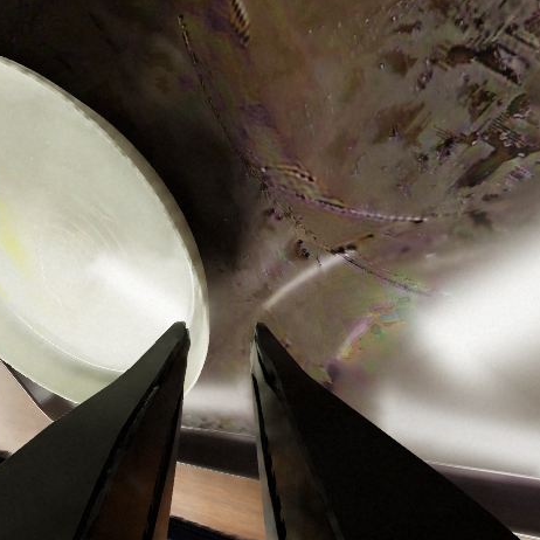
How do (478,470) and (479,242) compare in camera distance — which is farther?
(478,470)

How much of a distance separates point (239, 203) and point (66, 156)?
0.076 metres

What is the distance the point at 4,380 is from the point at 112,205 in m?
0.266

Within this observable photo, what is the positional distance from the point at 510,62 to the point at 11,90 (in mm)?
160

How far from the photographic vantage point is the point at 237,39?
0.078 metres

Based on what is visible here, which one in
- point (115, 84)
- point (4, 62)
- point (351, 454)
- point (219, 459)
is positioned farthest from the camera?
point (219, 459)

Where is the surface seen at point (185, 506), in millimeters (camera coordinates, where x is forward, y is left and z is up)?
(267, 86, -229)

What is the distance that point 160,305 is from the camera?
0.132m

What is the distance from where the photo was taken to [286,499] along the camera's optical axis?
0.051m

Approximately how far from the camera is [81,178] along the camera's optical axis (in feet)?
0.345

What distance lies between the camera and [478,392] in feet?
0.410

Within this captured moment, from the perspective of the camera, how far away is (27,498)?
0.099 ft

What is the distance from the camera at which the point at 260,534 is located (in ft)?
0.829

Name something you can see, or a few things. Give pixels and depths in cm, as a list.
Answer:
- white plate (29, 251): 13.3 cm

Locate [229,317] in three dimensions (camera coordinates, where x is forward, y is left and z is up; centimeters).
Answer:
(13.2, 2.1, -2.2)

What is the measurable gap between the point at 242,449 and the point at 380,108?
0.191 m

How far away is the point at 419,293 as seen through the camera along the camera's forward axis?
108 mm

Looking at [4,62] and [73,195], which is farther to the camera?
[73,195]
